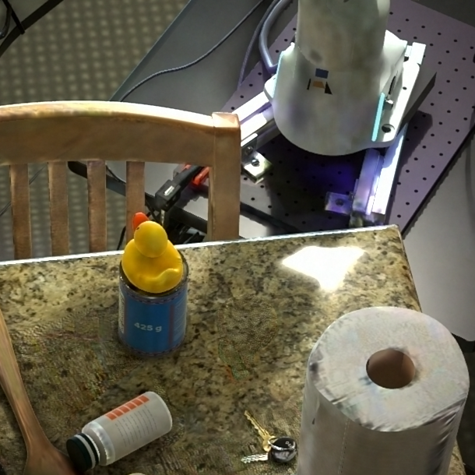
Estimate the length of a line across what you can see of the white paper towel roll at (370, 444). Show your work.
Actual size ≈ 14.7 cm
Opposite edges: (300, 429), (449, 461)
Size in pixels = √((449 − 300)² + (461 − 429)²) = 152 px
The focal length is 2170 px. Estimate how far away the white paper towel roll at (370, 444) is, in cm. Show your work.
Distance = focal length × actual size / size in pixels = 2170 × 14.7 / 152 = 209.9 cm
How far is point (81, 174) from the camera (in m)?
2.87
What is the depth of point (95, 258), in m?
2.48
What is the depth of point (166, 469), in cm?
230.0
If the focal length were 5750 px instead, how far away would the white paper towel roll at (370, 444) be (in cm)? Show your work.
Distance = focal length × actual size / size in pixels = 5750 × 14.7 / 152 = 556.1 cm
